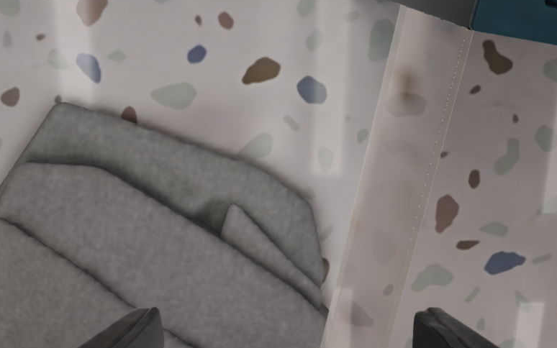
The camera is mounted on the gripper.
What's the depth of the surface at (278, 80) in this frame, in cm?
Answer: 31
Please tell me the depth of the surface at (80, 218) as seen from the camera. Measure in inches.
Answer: 12
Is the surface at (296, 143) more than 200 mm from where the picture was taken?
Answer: yes
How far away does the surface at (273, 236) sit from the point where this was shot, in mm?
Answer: 324
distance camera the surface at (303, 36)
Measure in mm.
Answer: 305
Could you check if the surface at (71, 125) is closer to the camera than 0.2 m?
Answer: no
